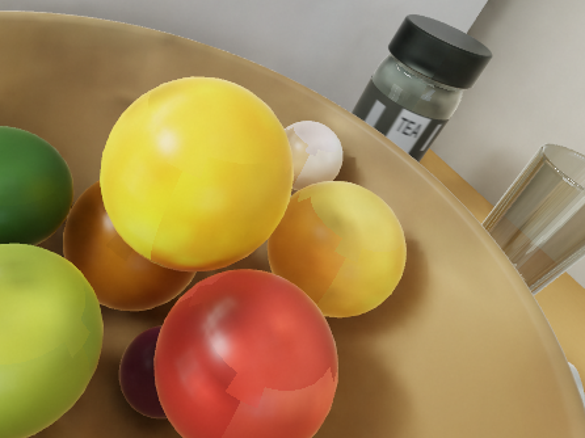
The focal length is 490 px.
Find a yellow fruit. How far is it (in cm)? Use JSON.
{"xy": [203, 184], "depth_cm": 16.3}
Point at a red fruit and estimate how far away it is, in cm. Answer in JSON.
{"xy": [274, 373], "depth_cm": 15.1}
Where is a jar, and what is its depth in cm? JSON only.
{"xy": [443, 55], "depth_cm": 32.0}
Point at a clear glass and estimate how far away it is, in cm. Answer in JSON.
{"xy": [563, 219], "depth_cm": 33.5}
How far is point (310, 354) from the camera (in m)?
0.158
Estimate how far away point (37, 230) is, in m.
0.202
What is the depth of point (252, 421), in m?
0.149
